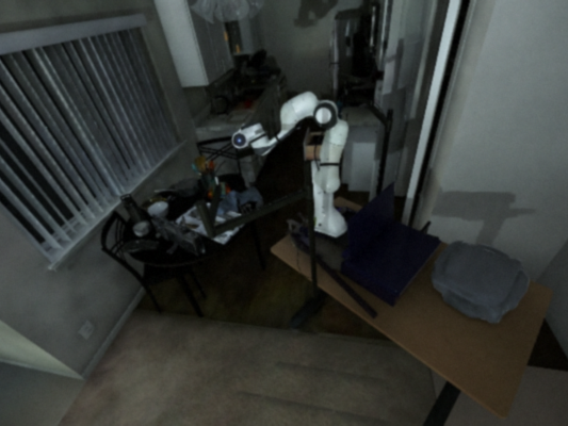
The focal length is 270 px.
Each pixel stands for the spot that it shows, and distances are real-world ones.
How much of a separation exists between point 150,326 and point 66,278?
760 mm

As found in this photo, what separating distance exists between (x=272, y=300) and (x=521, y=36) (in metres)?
2.215

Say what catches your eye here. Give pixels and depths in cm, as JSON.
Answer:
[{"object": "dark water bottle", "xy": [127, 205], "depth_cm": 199.2}, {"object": "chair", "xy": [153, 275], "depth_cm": 208.1}, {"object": "light blue towel", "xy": [229, 200], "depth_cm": 215.7}, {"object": "bag", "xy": [474, 276], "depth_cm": 124.1}, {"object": "laptop", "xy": [380, 259], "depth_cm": 133.4}]

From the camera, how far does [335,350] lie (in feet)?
6.392

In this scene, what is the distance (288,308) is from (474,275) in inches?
55.22

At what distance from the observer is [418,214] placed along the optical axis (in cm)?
219.9

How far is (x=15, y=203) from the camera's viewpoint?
1.558 meters

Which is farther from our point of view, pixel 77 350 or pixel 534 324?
pixel 77 350

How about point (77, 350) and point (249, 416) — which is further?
point (77, 350)

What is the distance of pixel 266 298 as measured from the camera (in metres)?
2.346

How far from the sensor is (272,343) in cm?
203.4

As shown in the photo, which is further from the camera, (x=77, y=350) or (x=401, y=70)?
(x=401, y=70)

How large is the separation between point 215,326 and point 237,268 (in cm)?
59.5

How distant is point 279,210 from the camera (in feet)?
10.775

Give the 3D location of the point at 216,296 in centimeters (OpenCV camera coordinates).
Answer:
(-60.6, 74.7, 241.5)

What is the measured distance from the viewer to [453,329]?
117.1 centimetres

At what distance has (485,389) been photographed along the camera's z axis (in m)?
0.996

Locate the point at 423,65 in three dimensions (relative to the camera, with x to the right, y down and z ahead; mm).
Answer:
(1207, -1283, 2379)
